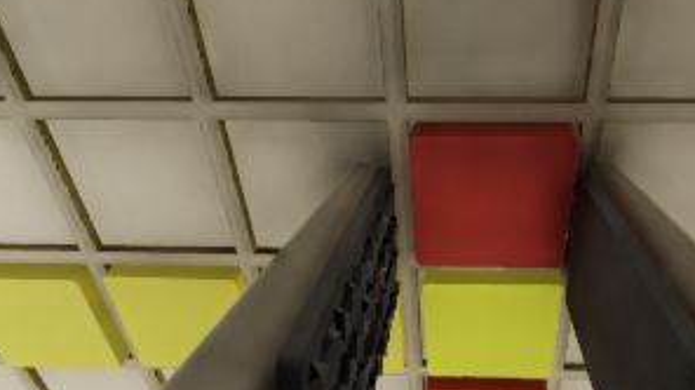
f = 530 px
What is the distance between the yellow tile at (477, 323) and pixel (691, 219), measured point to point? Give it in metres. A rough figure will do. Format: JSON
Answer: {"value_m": 0.04}
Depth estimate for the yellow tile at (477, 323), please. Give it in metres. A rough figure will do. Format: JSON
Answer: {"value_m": 0.10}
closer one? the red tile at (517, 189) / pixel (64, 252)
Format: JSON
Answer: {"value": "red tile at (517, 189)"}
